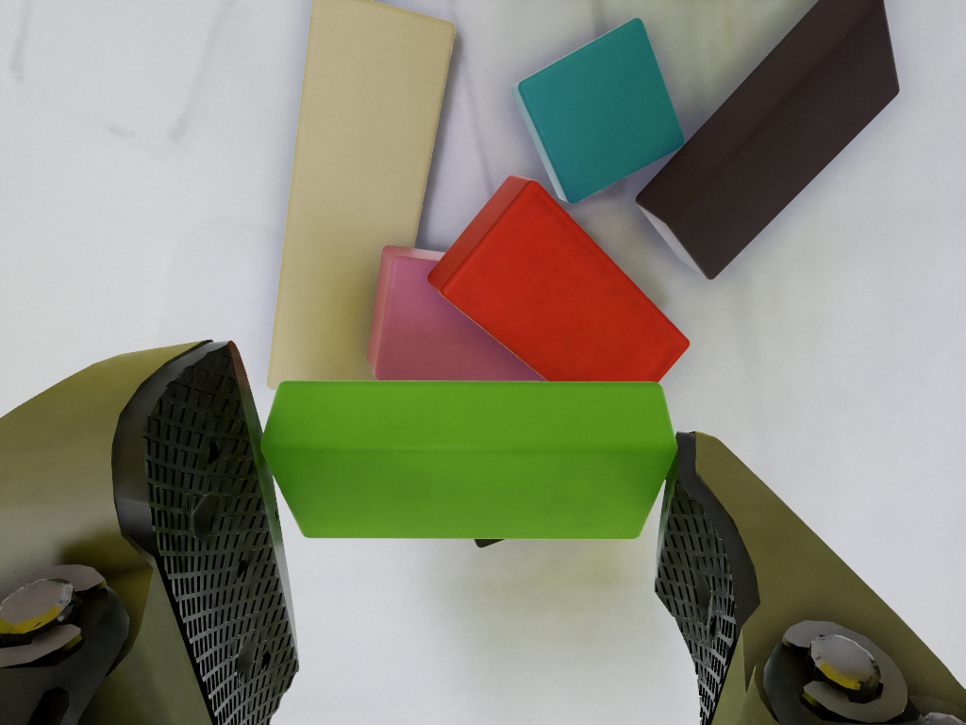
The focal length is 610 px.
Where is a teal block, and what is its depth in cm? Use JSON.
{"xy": [621, 123], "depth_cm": 13.6}
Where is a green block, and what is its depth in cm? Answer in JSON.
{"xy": [616, 478], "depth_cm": 9.2}
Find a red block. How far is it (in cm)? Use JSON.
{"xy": [580, 314], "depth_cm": 13.4}
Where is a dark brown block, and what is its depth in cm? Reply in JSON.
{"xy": [806, 116], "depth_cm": 13.2}
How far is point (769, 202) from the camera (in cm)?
14.4
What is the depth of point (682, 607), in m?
0.082
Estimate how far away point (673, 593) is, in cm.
8.5
